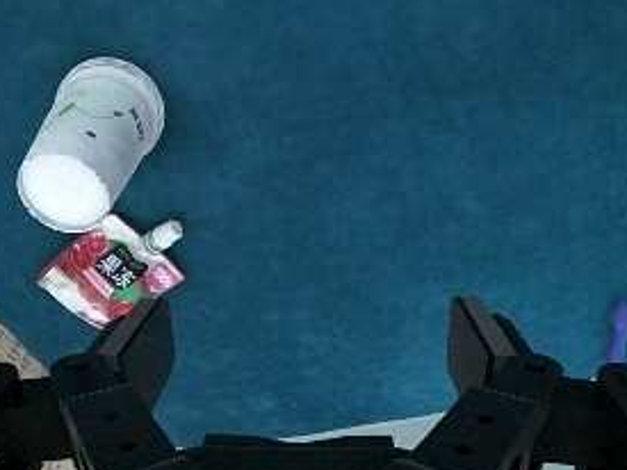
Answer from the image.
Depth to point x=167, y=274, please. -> 43.6 centimeters
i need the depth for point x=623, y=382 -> 9.7 centimeters
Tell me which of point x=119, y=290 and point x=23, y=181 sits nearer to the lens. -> Point x=23, y=181
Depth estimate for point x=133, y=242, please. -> 41.4 centimeters
